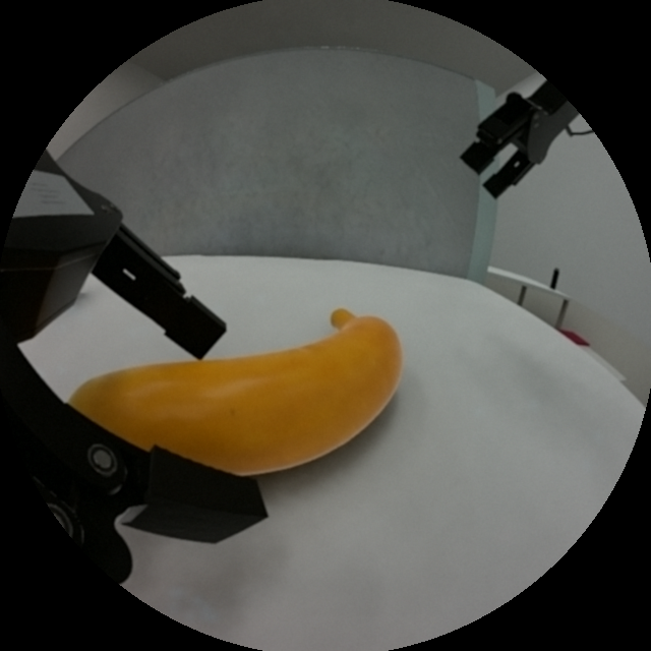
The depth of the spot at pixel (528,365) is 14.6 cm.
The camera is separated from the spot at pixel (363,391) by 7.0 cm.
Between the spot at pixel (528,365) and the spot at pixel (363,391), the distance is 18.7 cm.
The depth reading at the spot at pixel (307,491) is 6.4 cm.
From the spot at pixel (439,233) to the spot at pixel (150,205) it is 87.8 cm.
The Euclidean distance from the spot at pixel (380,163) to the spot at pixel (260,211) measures 32.8 cm.
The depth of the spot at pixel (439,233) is 51.0 cm.
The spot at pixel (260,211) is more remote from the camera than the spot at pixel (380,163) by 7.1 cm.
